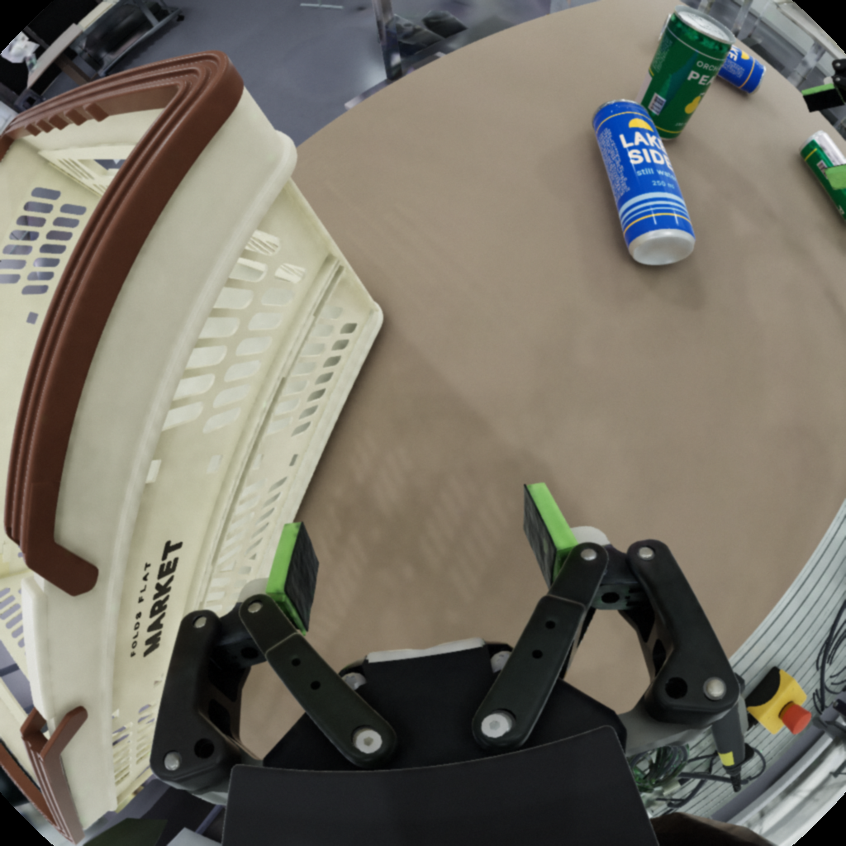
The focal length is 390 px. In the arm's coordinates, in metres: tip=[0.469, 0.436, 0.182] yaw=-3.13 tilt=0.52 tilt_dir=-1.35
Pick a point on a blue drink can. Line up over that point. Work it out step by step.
Blue drink can: at (652, 220)
Where the gripper would land: (431, 484)
Error right in the picture ≈ 0.177 m
Error up in the picture ≈ 0.143 m
Picture right, in the arm's axes = (cos(yaw), sin(yaw)) = (cos(-3.13), sin(-3.13)) = (-1.000, -0.012)
Picture up, in the arm's axes = (-sin(yaw), cos(yaw)) = (0.012, -1.000)
Move = error right * picture right + error up * picture up = 0.177 * (-1.000, -0.012) + 0.143 * (0.012, -1.000) = (-0.175, -0.145) m
Goal = tip + move = (0.469, 0.436) + (-0.175, -0.145) = (0.294, 0.291) m
Length of the move = sqrt((-0.175)^2 + (-0.145)^2) = 0.227 m
Lined up before the move (within 0.02 m)? 0.227 >= 0.02, so no
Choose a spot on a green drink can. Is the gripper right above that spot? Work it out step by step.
Green drink can: at (674, 106)
Where the gripper would land: (431, 484)
Error right in the picture ≈ 0.260 m
Error up in the picture ≈ 0.264 m
Picture right, in the arm's axes = (cos(yaw), sin(yaw)) = (cos(-3.13), sin(-3.13)) = (-1.000, -0.012)
Picture up, in the arm's axes = (-sin(yaw), cos(yaw)) = (0.012, -1.000)
Move = error right * picture right + error up * picture up = 0.260 * (-1.000, -0.012) + 0.264 * (0.012, -1.000) = (-0.257, -0.267) m
Goal = tip + move = (0.469, 0.436) + (-0.257, -0.267) = (0.212, 0.169) m
Length of the move = sqrt((-0.257)^2 + (-0.267)^2) = 0.371 m
Lined up (within 0.02 m)? 0.371 >= 0.02, so no
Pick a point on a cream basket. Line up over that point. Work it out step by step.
Cream basket: at (197, 390)
Where the gripper would land: (431, 484)
Error right in the picture ≈ -0.171 m
Error up in the picture ≈ 0.097 m
Picture right, in the arm's axes = (cos(yaw), sin(yaw)) = (cos(-3.13), sin(-3.13)) = (-1.000, -0.012)
Picture up, in the arm's axes = (-sin(yaw), cos(yaw)) = (0.012, -1.000)
Move = error right * picture right + error up * picture up = -0.171 * (-1.000, -0.012) + 0.097 * (0.012, -1.000) = (0.172, -0.095) m
Goal = tip + move = (0.469, 0.436) + (0.172, -0.095) = (0.641, 0.341) m
Length of the move = sqrt(0.172^2 + (-0.095)^2) = 0.196 m
Lined up before the move (within 0.02 m)? 0.196 >= 0.02, so no
